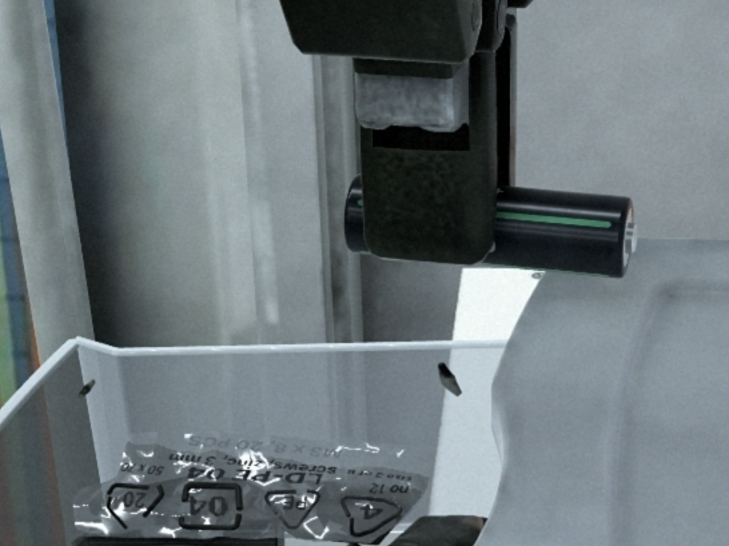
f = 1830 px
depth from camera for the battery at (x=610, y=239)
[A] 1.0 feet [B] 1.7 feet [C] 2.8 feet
[A] 1.0 feet
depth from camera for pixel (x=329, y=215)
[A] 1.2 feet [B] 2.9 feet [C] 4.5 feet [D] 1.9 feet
[C] 4.5 feet
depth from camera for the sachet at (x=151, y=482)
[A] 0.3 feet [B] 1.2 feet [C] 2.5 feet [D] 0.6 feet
[B] 1.2 feet
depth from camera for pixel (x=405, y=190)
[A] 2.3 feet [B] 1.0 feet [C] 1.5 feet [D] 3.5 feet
[B] 1.0 feet
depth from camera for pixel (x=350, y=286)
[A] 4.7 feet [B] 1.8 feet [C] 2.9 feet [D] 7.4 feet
[A] 4.7 feet
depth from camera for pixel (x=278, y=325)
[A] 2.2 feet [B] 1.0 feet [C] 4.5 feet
[C] 4.5 feet
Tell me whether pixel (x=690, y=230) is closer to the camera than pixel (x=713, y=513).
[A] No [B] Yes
[A] No
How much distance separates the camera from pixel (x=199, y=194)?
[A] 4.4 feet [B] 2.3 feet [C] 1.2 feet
[A] 4.4 feet
